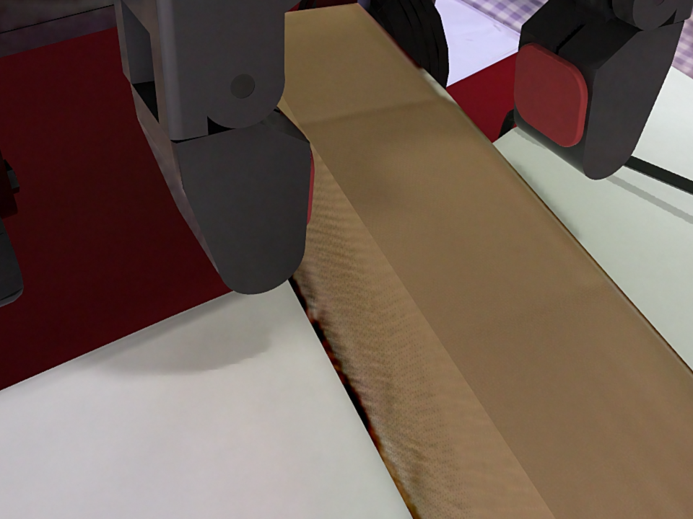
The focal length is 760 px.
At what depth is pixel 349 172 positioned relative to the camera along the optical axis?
0.23 m

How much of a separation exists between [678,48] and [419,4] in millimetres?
396

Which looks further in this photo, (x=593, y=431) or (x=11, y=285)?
(x=11, y=285)

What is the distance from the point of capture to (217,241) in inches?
7.79

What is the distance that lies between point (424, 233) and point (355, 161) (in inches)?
1.39

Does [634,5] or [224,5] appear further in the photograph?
[634,5]

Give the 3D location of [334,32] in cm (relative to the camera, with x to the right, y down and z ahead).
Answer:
(-0.4, -8.5, 28.5)

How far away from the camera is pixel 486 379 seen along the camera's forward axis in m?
0.18

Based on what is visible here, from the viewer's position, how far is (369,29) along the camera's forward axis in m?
0.29

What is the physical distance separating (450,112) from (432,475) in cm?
12.3

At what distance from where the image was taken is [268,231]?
0.20 m

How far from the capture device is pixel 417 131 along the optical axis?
0.25 metres

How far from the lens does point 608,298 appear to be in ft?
0.68

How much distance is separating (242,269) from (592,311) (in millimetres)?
96

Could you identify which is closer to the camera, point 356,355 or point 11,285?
point 356,355

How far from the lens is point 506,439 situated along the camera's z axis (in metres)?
0.17

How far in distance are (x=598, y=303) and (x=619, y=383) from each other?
0.086 ft

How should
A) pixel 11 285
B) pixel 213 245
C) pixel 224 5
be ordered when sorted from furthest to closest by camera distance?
pixel 11 285, pixel 213 245, pixel 224 5

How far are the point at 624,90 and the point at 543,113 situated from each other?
0.03 m

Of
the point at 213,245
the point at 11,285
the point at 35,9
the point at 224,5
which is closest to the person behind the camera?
the point at 224,5

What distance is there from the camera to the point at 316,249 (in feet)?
0.79

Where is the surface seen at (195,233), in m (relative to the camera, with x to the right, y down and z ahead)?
(-0.042, -0.007, 0.214)

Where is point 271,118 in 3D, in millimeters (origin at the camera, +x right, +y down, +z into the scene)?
(-19, -36, 195)
